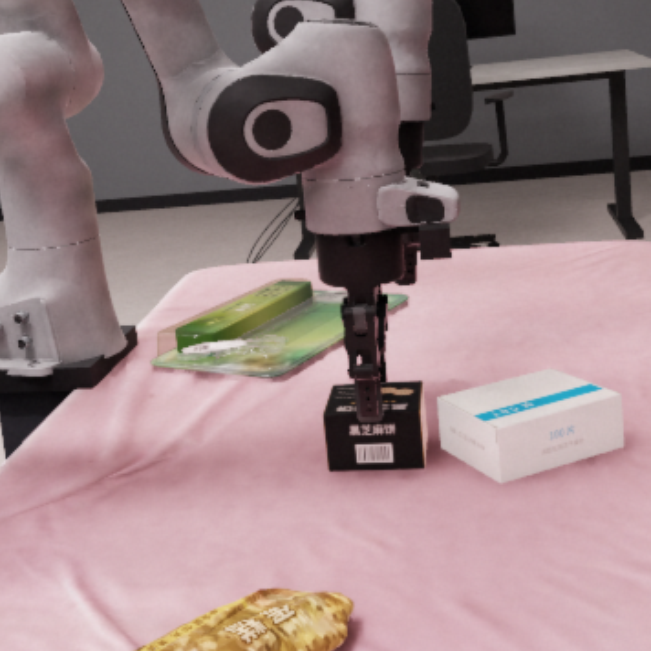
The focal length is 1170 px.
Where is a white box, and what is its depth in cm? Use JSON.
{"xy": [509, 439], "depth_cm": 95.2}
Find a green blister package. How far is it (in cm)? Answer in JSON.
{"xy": [277, 344], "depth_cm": 131.8}
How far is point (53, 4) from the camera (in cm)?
134.8
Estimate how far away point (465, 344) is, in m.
1.332
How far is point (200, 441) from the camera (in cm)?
112.7
